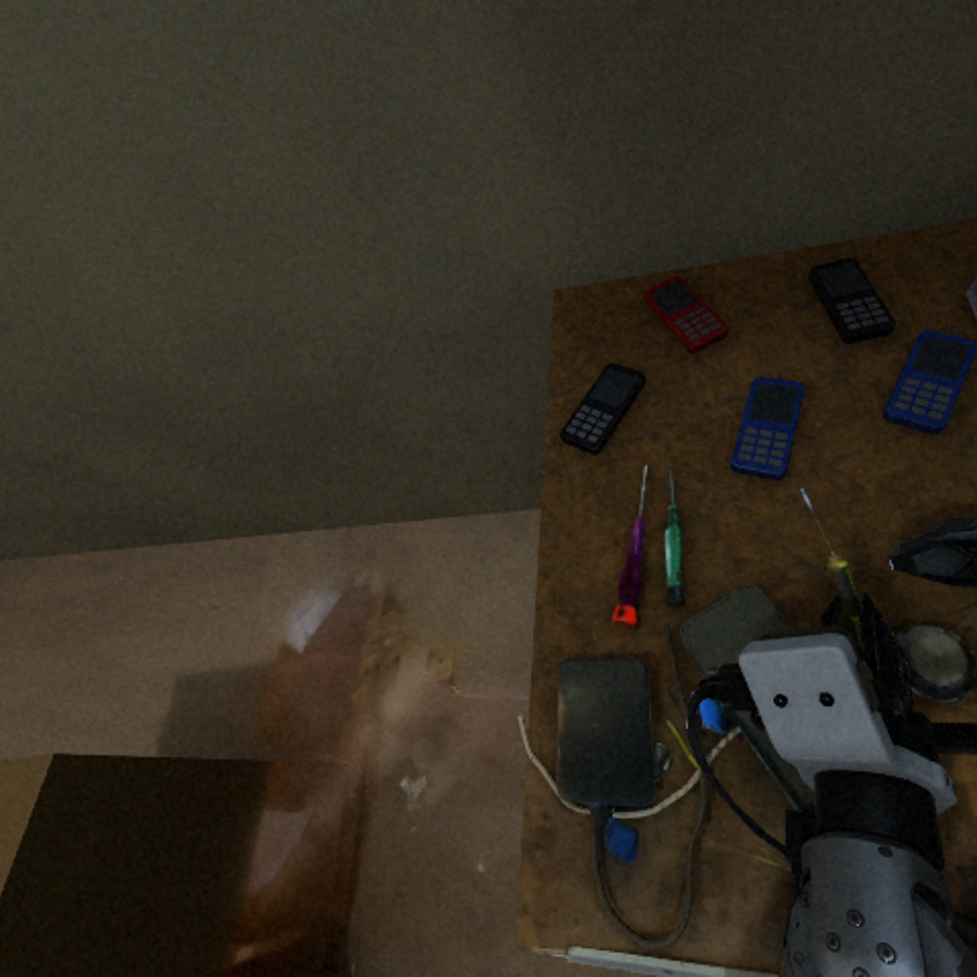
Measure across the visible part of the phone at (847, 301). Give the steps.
Physical span ~ 5.4 cm
Edge pixels: (828, 314), (872, 287)
Apparent span = sqrt((872 - 828)**2 + (314 - 287)**2) = 52 px
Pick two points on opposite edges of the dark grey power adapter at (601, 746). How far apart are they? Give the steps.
Physical span ~ 7.3 cm
Edge pixels: (557, 746), (653, 746)
Apparent span = 653 - 557 = 96 px
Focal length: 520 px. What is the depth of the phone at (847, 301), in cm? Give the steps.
Distance = focal length * physical span / apparent span = 520 * 5.4 / 52 = 54.0 cm
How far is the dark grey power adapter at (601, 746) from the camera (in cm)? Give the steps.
Distance = focal length * physical span / apparent span = 520 * 7.3 / 96 = 39.5 cm
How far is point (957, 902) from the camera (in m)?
0.330
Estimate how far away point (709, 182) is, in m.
0.591
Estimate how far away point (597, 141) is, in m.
0.555
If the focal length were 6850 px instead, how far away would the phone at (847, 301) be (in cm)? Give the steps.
Distance = focal length * physical span / apparent span = 6850 * 5.4 / 52 = 711.3 cm
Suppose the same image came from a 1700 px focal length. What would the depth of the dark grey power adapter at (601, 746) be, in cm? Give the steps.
Distance = focal length * physical span / apparent span = 1700 * 7.3 / 96 = 129.3 cm
